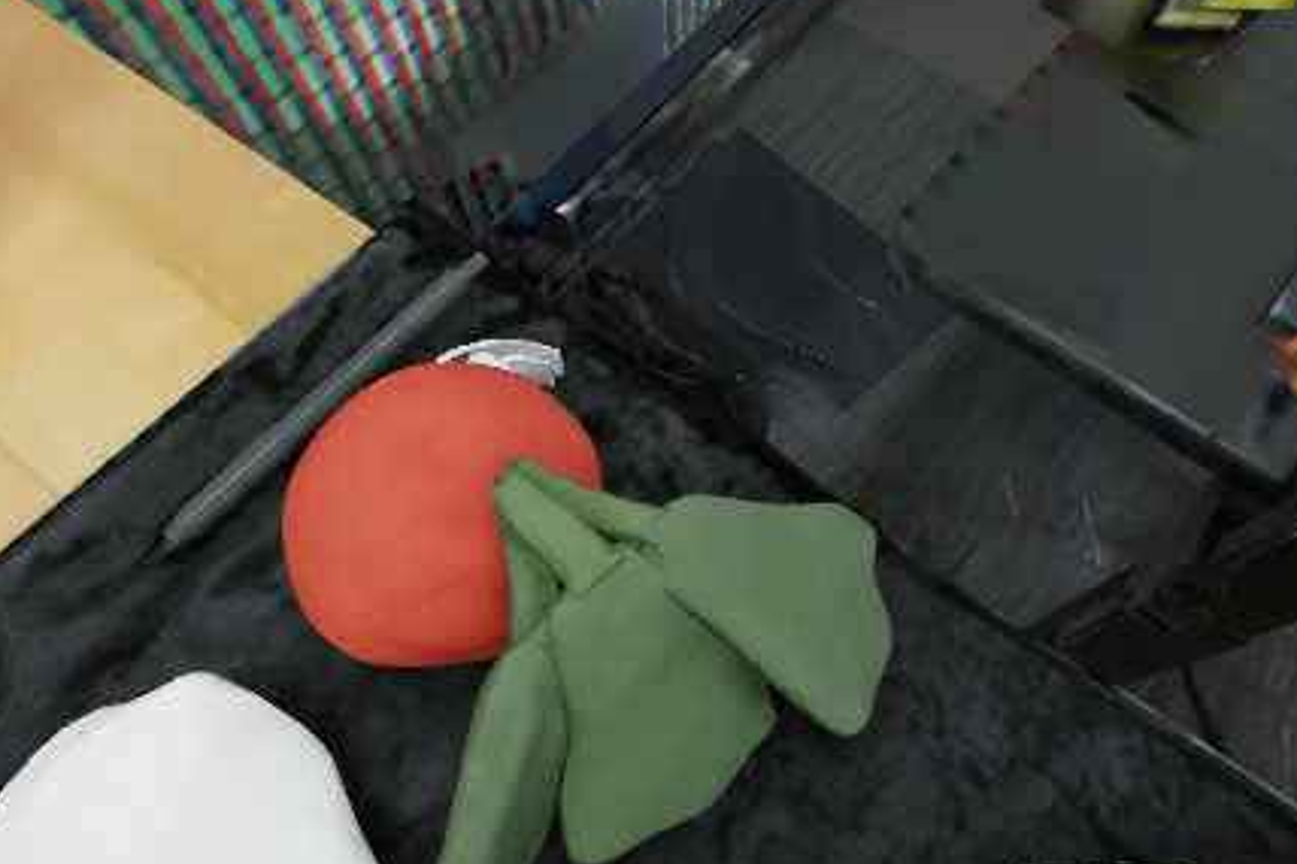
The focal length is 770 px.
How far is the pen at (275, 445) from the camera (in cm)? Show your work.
True size ~ 14.2 cm
Edge pixels: (142, 564), (487, 257)
Size in pixels = sqrt((487 - 142)**2 + (564 - 257)**2) = 462 px
Distance = focal length * true size / size in pixels = 770 * 14.2 / 462 = 23.7 cm
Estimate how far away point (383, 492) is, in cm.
17.7
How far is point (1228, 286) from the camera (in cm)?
34.2
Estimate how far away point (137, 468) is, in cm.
24.8
